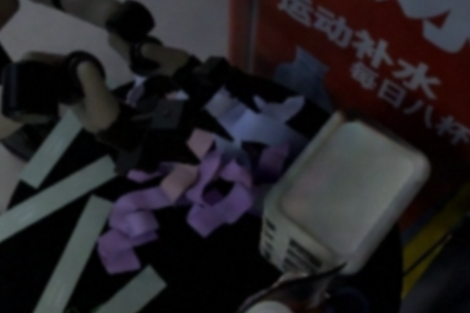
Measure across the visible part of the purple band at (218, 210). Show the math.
Real size ≈ 14.9 cm
Endpoints: (190, 225), (259, 189)
Apparent size = √((259 − 190)² + (225 − 189)²) = 78 px
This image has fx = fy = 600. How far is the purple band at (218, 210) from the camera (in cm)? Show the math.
Distance from the camera = focal length × real size / apparent size = 600 × 14.9 / 78 = 114.6 cm
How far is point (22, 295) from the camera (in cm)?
112.7
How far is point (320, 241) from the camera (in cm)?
85.0
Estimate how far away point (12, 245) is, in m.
1.168
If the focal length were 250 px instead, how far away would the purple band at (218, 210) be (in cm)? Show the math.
Distance from the camera = focal length × real size / apparent size = 250 × 14.9 / 78 = 47.8 cm
